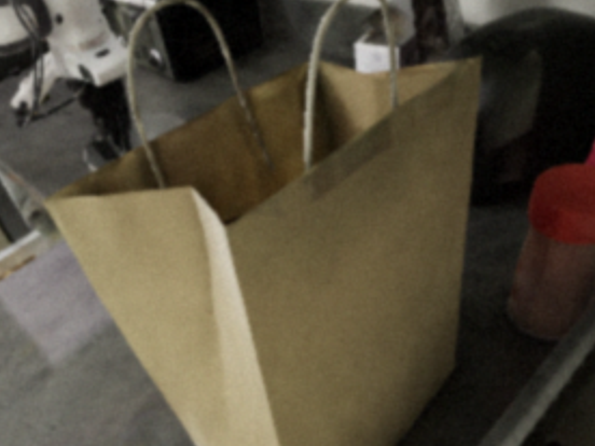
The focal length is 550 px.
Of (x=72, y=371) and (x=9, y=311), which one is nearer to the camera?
(x=72, y=371)

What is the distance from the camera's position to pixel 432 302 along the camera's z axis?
1.547ft

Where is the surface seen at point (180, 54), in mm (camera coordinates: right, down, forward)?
(-242, -331, 1104)

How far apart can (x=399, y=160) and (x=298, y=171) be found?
137mm

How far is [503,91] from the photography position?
670 mm

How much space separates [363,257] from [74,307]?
48.0 centimetres

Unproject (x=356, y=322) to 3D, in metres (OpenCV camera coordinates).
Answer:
(0.039, 0.071, 0.388)

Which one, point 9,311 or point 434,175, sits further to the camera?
point 9,311

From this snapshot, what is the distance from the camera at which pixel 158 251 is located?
359mm

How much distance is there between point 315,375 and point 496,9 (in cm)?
75.2

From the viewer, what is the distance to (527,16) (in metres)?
0.736

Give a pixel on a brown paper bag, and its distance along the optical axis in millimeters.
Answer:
(354, 216), 344 millimeters

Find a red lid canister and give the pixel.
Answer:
[574,251]

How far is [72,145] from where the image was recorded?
1021 mm

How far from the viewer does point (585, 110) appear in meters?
0.726

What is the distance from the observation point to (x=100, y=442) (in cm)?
54.3

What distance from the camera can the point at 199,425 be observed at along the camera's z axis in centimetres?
43.0

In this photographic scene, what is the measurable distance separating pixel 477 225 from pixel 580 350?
0.287 metres
